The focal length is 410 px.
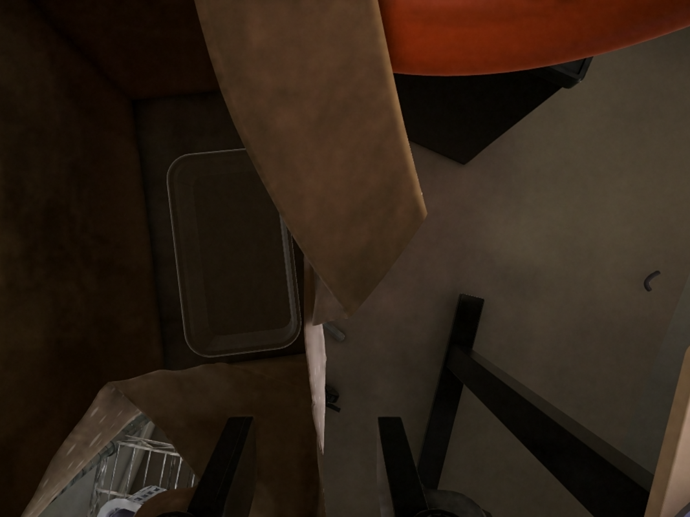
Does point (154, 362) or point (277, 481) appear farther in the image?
point (154, 362)

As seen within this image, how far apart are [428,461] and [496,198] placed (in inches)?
36.68

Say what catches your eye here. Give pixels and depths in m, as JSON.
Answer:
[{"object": "wire rack", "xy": [104, 453], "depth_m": 0.736}]

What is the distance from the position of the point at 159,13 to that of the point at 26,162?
129 millimetres

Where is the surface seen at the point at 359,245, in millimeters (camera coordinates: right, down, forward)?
(2, -2, 61)

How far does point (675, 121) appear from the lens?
1482 mm

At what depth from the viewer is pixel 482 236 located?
4.829ft

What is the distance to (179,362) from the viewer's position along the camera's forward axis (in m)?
0.451

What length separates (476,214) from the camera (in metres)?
1.472

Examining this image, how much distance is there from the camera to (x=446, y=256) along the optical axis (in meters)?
1.470

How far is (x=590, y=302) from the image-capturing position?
1.474m

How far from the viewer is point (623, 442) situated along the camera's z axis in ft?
4.831

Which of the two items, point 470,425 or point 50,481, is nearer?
point 50,481

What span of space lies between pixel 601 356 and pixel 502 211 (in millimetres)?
615

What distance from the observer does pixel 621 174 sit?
4.851 ft

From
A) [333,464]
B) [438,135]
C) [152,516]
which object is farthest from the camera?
[333,464]

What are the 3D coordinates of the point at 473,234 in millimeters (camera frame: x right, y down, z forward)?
(453, -83, 1472)

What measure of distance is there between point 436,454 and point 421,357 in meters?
0.320
